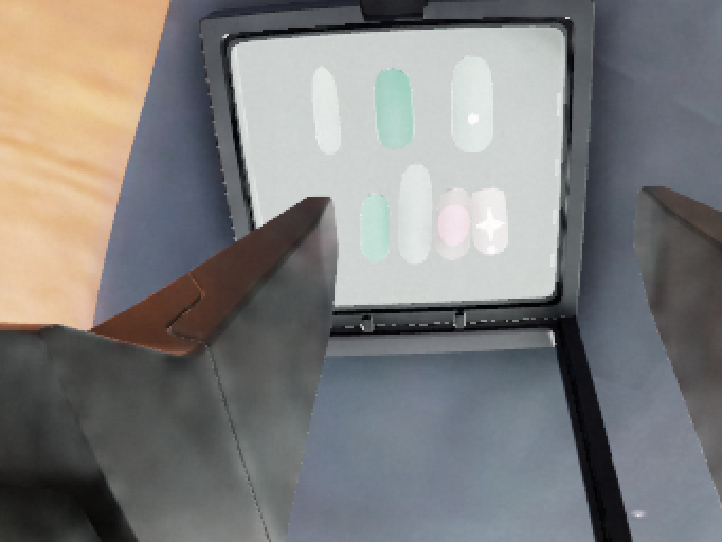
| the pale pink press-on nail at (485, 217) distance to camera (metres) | 0.172 |
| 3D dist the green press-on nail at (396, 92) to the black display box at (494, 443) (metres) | 0.086 |
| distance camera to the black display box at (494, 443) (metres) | 0.159 |
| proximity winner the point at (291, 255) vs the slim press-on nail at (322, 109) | point at (291, 255) |
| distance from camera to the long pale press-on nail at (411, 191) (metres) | 0.170 |
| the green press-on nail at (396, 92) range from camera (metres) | 0.157 |
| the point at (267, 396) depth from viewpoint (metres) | 0.079 |
